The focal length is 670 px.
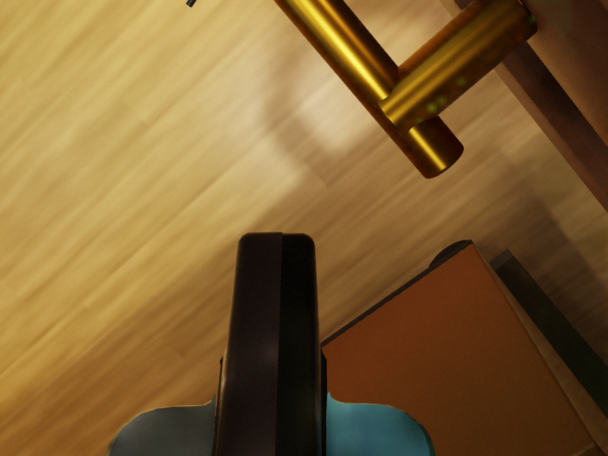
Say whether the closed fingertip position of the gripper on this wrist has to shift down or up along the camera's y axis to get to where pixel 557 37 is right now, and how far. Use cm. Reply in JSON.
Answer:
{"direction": "up", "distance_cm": 4.1}

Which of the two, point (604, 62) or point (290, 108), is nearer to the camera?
point (604, 62)

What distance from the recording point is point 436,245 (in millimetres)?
969

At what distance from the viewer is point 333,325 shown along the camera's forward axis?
1016mm

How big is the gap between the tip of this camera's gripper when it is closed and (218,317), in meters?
0.933

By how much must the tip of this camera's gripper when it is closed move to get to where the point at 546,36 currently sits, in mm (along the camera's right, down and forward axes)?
(49, -43, 22)

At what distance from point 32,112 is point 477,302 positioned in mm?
645

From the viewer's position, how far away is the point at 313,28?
0.411ft

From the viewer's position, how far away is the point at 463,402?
0.595 metres

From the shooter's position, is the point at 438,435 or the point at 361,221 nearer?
the point at 438,435

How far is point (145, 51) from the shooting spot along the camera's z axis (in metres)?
0.894

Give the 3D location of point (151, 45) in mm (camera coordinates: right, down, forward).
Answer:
(-203, -243, 891)

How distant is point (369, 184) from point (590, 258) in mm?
339

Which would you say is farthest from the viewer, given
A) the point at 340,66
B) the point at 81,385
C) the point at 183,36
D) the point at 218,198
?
the point at 81,385

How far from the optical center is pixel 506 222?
3.129 feet

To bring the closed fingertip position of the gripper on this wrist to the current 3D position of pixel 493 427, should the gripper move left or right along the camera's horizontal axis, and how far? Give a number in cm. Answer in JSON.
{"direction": "right", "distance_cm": 15.7}

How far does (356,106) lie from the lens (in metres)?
0.908

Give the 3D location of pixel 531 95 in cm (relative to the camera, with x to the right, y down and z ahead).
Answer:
(6.1, -3.5, 17.8)

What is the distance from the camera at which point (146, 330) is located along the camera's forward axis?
3.378 ft

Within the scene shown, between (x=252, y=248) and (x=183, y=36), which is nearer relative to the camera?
(x=252, y=248)

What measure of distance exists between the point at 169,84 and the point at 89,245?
27.0 centimetres

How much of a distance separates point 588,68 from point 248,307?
0.246 ft

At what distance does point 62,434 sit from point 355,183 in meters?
0.635

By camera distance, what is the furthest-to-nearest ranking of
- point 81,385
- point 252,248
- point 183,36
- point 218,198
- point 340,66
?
point 81,385, point 218,198, point 183,36, point 340,66, point 252,248

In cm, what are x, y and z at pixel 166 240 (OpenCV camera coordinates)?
(-20.1, 1.8, 98.0)

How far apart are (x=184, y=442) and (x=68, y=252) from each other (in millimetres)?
978

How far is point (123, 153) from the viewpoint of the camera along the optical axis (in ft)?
3.086
